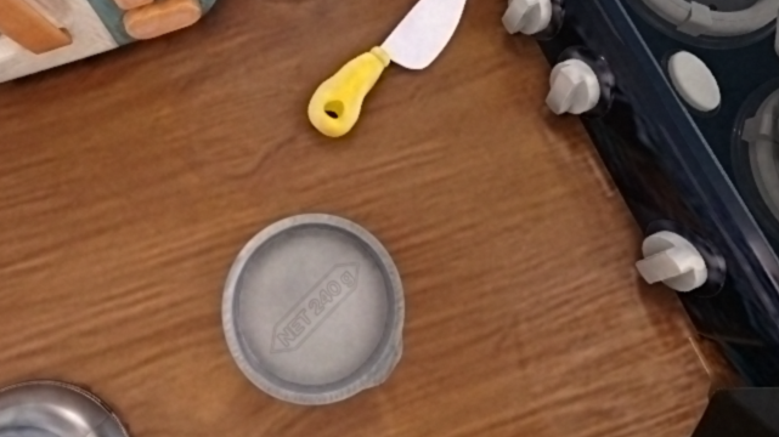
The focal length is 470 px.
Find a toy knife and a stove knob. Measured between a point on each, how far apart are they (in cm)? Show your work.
Toy knife: at (424, 39), depth ~ 25.5 cm
Stove knob: at (573, 84), depth ~ 22.4 cm
Offset across the image ~ 7.0 cm
Depth offset = 25.5 - 22.4 = 3.1 cm
Straight-line distance = sqrt(offset across the image**2 + depth offset**2) = sqrt(7.0**2 + 3.1**2) = 7.7 cm
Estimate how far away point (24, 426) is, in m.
0.198
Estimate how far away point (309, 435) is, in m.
0.210
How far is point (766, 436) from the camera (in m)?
0.044
